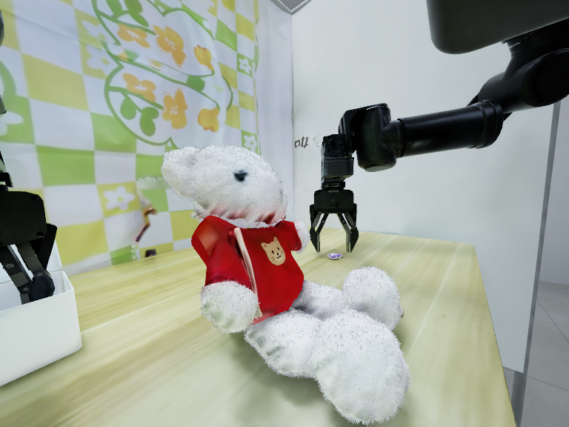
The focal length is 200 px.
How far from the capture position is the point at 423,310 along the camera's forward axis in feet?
0.791

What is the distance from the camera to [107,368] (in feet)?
0.582

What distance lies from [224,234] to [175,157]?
8.0 centimetres

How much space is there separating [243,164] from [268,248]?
0.084 meters

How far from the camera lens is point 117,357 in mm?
189

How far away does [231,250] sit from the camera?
159 mm

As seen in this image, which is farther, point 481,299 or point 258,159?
point 481,299

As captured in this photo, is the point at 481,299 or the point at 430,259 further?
the point at 430,259

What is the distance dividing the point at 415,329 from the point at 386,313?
0.210ft

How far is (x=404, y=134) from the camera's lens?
15.07 inches

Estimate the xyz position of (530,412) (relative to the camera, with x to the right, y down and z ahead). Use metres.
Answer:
(0.945, 0.766, 0.782)

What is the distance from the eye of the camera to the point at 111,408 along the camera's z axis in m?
0.144

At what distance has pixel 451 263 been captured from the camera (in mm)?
379

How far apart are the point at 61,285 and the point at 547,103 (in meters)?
0.739

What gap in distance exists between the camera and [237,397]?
0.149 m

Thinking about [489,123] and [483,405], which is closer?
[483,405]

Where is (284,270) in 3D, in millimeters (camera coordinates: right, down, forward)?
(0, 56, 202)

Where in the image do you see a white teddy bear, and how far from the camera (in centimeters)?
[361,325], 14.0 centimeters
